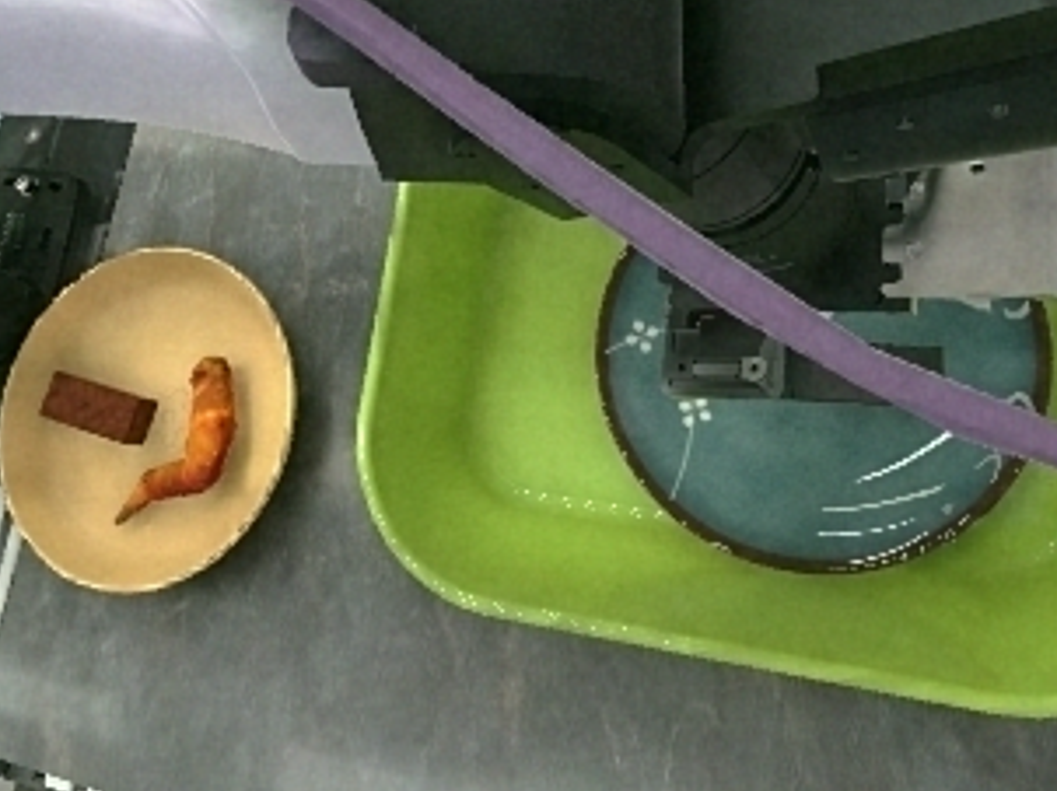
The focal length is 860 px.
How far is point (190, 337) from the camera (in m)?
0.529
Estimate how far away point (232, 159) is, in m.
0.555
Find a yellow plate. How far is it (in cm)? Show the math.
Pixel: (50, 474)
Opposite edges: (145, 249), (145, 591)
Apparent size = 591 - 249 = 342 px
True size ≈ 20.1 cm
Depth = focal length × true size / apparent size = 860 × 20.1 / 342 = 50.5 cm
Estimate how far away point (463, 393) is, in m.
0.471
